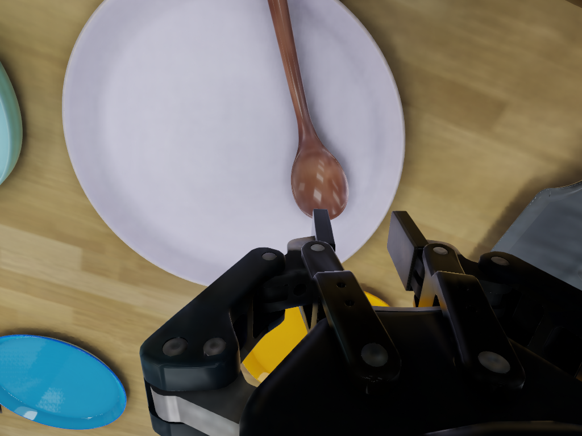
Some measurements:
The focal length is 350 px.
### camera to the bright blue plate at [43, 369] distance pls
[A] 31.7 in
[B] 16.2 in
[B]

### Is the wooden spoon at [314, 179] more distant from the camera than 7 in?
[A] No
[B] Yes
[B]

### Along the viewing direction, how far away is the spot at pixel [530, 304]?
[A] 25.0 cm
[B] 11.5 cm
[B]

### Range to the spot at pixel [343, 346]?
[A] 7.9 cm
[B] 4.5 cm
[A]

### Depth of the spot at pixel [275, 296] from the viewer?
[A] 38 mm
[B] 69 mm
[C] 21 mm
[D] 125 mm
[D]

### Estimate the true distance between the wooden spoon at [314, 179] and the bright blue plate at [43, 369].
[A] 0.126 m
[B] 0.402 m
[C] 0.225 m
[B]

